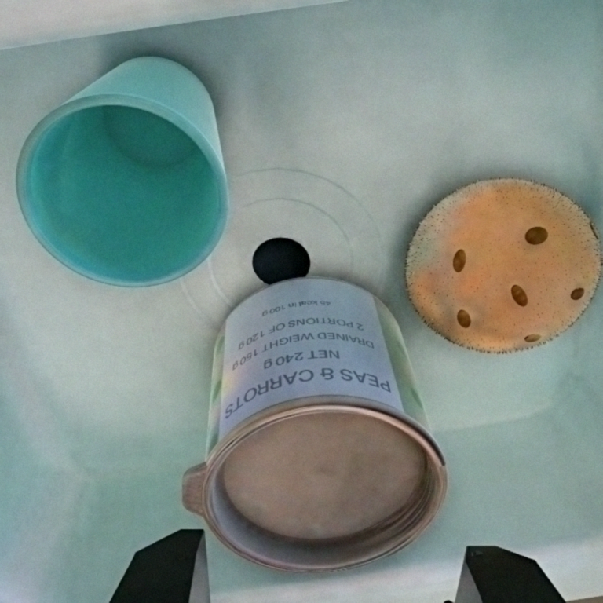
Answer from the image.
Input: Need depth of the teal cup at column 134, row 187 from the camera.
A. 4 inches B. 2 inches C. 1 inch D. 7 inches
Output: D.
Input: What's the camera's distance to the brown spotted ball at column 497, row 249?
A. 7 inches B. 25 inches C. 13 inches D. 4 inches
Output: A.
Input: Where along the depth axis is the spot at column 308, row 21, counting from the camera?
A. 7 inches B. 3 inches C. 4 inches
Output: A.
